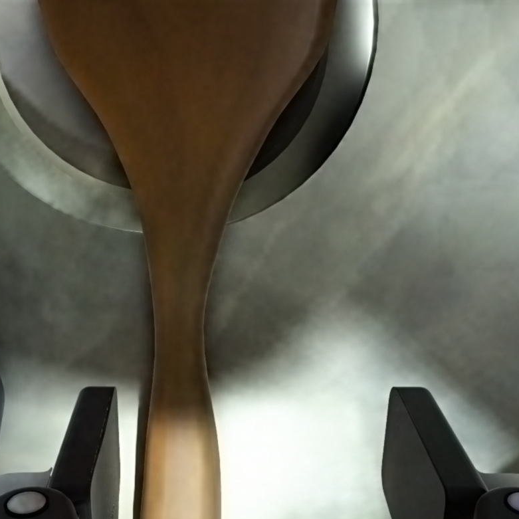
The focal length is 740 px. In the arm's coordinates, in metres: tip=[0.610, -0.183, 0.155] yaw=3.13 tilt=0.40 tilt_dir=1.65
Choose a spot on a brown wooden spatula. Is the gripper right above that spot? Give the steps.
Brown wooden spatula: pixel (190, 63)
Where the gripper would land: (228, 205)
Gap right in the image ≈ -0.010 m
Gap up in the image ≈ 0.039 m
Image right, in the arm's axes = (cos(yaw), sin(yaw)) = (cos(3.13), sin(3.13)) = (-1.000, 0.012)
Image up, in the arm's axes = (-sin(yaw), cos(yaw)) = (-0.012, -1.000)
Move = gap right × image right + gap up × image up = -0.010 × (-1.000, 0.012) + 0.039 × (-0.012, -1.000) = (0.010, -0.039) m
Target = tip + move = (0.610, -0.183) + (0.010, -0.039) = (0.620, -0.222) m
Distance to move = √(0.010² + (-0.039)²) = 0.040 m
Lined up (within 0.02 m)? 0.040 ≥ 0.02, so no
